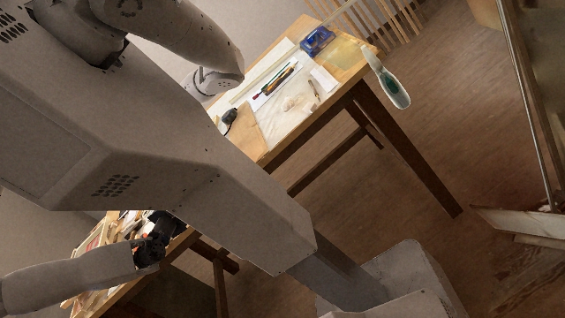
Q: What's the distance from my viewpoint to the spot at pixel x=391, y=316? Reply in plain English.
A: Roughly 1.07 m from the viewpoint.
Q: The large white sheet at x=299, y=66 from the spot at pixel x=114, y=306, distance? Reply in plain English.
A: Best guess: 1.18 m.
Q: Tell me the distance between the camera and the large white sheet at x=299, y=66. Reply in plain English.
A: Roughly 1.44 m.
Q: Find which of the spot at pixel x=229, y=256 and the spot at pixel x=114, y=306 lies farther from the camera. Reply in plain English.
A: The spot at pixel x=229, y=256 is more distant.
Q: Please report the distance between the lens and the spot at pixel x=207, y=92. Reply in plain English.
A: Depth: 1.11 m.
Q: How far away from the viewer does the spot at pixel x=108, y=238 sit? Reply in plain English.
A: Close to 1.52 m.
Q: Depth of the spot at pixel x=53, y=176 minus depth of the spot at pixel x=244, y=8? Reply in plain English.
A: Close to -2.24 m.
